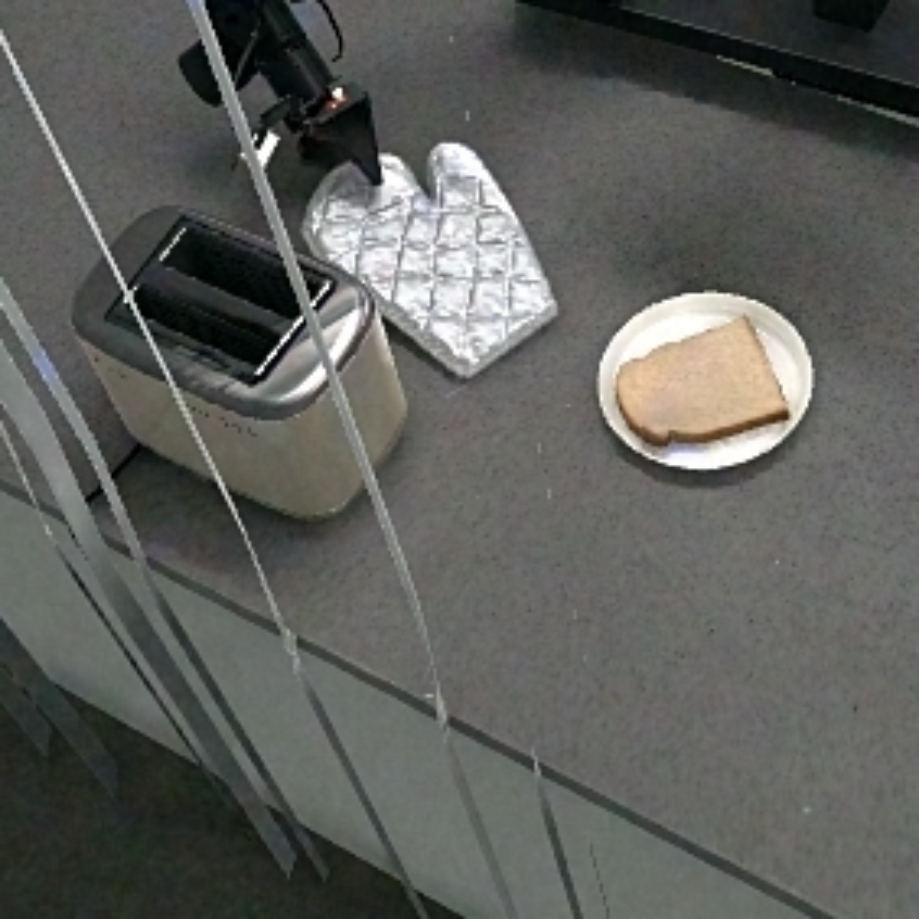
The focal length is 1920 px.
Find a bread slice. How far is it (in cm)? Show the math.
Pixel: (741, 395)
Opposite edges: (623, 420), (771, 365)
Size in pixels = sqrt((771 - 623)^2 + (420 - 365)^2) = 158 px
True size ≈ 14.0 cm
Distance from the camera = focal length * true size / size in pixels = 1920 * 14.0 / 158 = 170.1 cm
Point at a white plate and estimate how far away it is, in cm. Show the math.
Pixel: (653, 324)
Opposite edges: (596, 381), (810, 381)
Size in pixels = 810 - 596 = 214 px
True size ≈ 18.9 cm
Distance from the camera = focal length * true size / size in pixels = 1920 * 18.9 / 214 = 169.6 cm
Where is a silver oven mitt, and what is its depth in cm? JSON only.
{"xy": [360, 223], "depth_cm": 181.4}
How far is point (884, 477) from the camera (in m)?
1.641
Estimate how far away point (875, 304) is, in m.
1.733
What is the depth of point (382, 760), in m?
1.910
